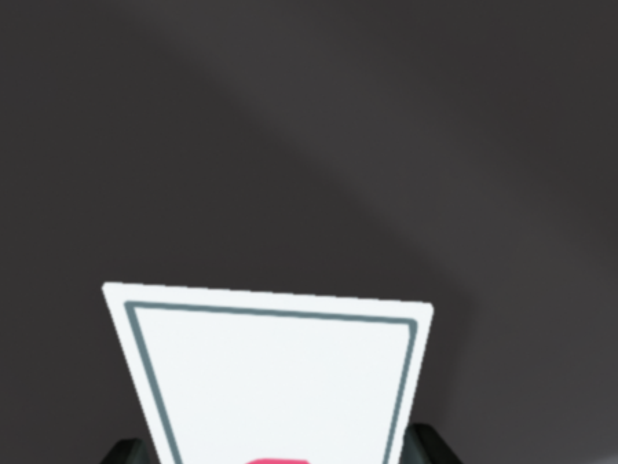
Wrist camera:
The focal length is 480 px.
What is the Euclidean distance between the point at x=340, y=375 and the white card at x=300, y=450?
2.0 cm
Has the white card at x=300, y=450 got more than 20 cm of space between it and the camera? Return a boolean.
False
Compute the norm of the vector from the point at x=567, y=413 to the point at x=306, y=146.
7.6 cm
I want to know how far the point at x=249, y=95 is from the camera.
6.8 cm
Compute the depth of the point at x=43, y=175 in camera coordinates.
7.1 cm
